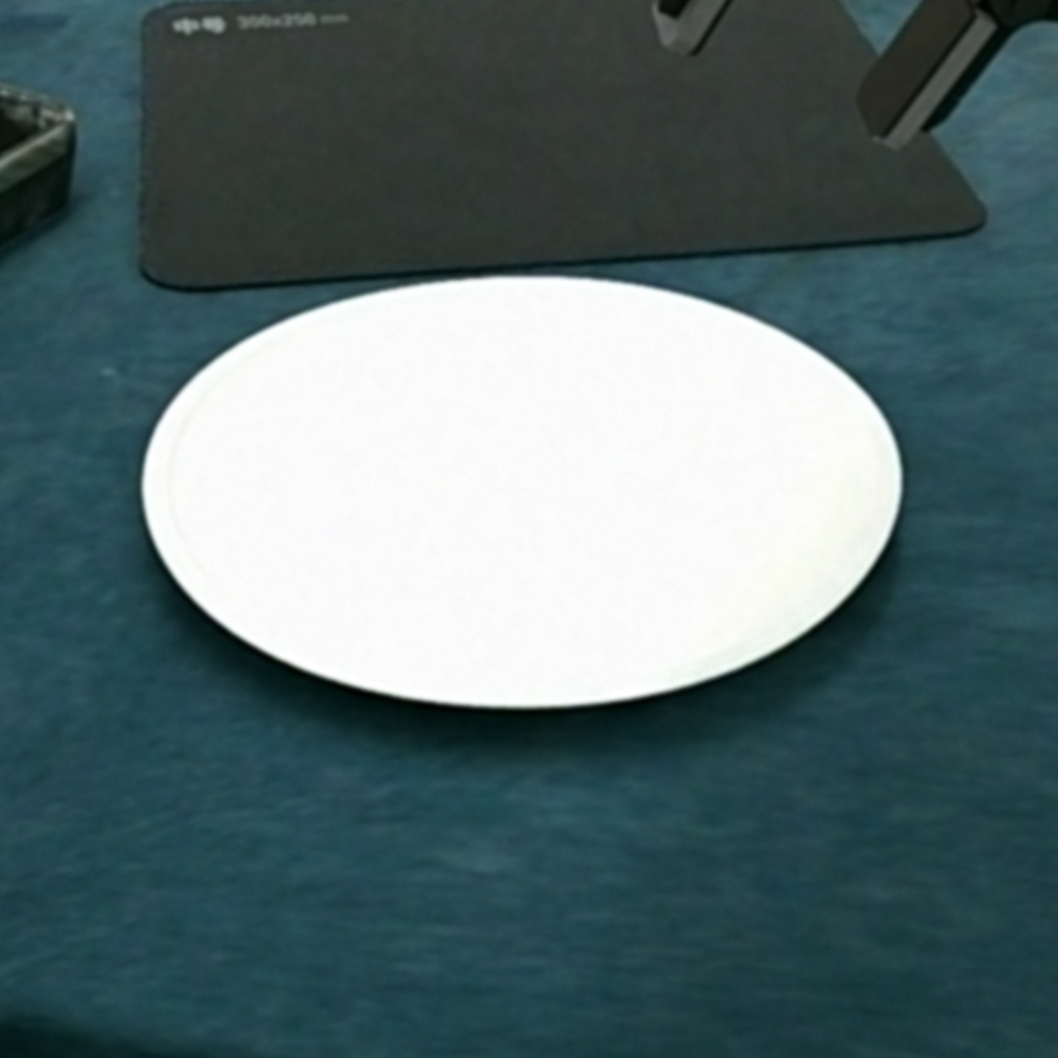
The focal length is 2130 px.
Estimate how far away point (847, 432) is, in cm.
61.5
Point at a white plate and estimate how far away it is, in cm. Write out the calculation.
Pixel: (600, 452)
Opposite edges: (143, 493), (898, 493)
Apparent size = 898 - 143 = 755 px
Real size ≈ 20.6 cm
Distance from the camera = focal length * real size / apparent size = 2130 * 20.6 / 755 = 58.1 cm
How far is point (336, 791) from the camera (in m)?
0.508
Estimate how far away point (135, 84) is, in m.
0.843
